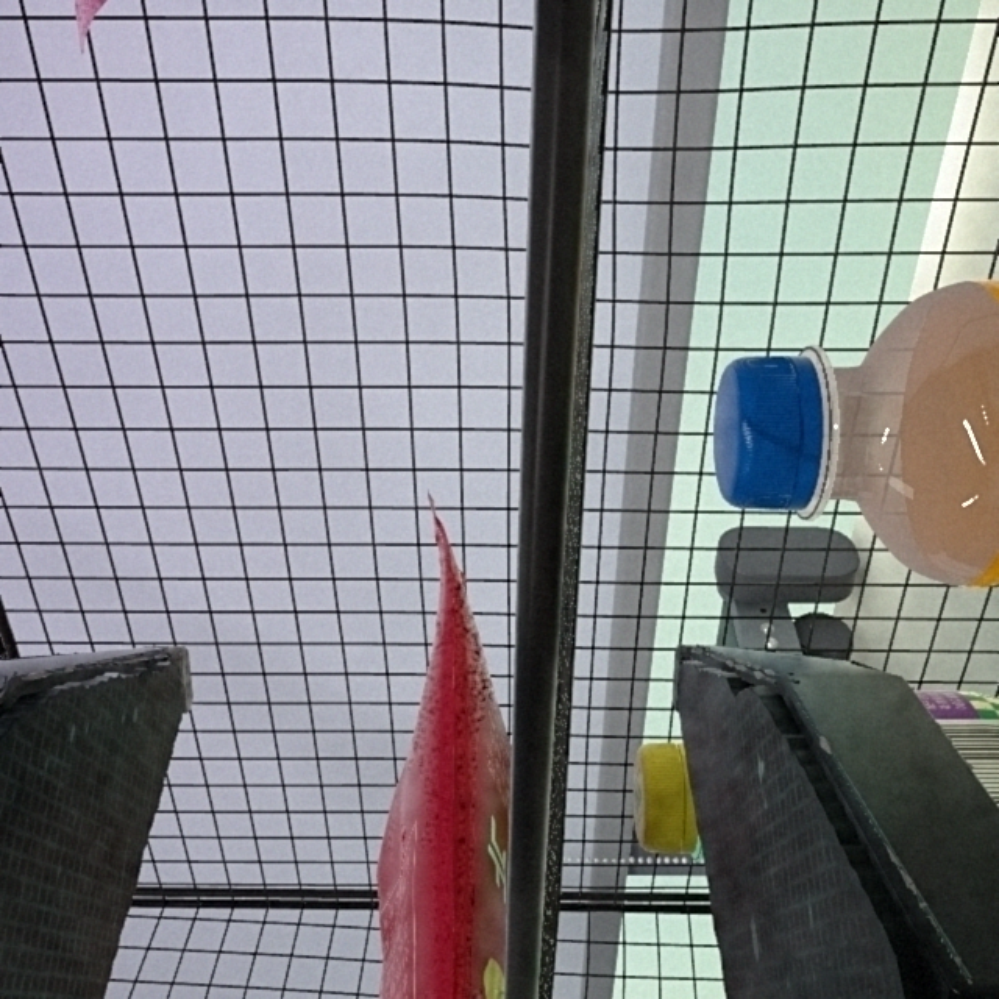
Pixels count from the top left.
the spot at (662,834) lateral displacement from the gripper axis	Right by 0.05 m
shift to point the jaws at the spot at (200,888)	Left by 0.10 m / down by 0.21 m
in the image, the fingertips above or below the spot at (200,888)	Above
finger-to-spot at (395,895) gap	0.15 m
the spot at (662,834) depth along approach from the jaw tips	0.17 m
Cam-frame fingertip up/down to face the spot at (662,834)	Down
